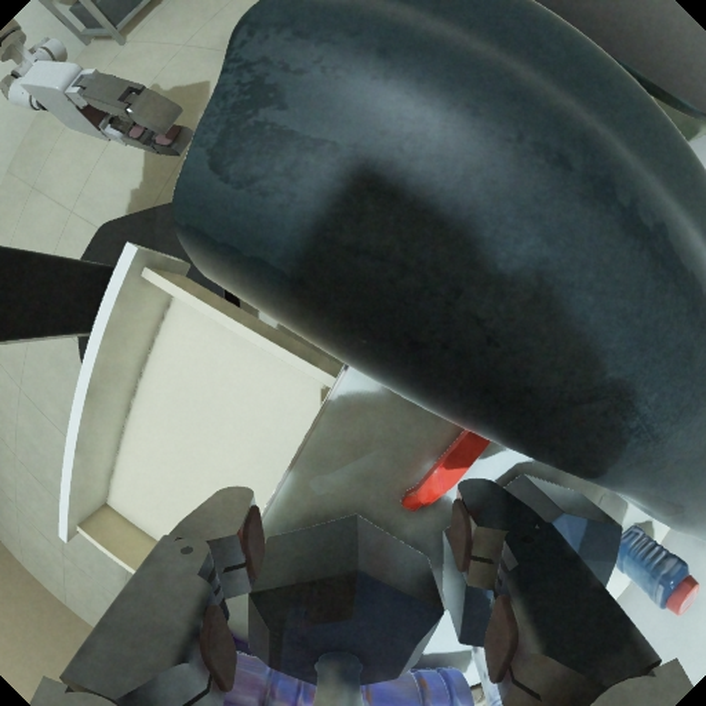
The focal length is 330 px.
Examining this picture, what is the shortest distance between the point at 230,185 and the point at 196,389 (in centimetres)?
30.3

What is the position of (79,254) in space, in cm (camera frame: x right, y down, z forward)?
(-110.9, -39.9, 96.8)

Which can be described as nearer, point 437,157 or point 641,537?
point 437,157

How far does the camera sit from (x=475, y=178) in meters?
0.090

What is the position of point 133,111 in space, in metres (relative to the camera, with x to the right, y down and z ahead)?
(-0.226, -0.249, 0.219)

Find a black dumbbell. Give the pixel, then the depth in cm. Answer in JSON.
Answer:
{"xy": [346, 629], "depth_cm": 14.4}

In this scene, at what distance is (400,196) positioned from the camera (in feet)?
0.321

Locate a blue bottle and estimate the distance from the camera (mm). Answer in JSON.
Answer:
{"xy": [652, 575], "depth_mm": 181}

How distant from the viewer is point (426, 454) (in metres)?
0.239

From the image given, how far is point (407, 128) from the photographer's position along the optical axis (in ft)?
0.284

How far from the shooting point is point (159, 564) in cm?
8.1

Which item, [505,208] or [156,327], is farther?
[156,327]

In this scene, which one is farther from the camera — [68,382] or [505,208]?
[68,382]

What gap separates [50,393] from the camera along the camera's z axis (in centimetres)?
102.6

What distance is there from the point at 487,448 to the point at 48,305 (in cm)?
63.6

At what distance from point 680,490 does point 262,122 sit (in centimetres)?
31.6

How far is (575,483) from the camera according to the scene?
24.5cm

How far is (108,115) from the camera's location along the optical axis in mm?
275

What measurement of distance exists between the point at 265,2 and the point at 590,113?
5.57 inches
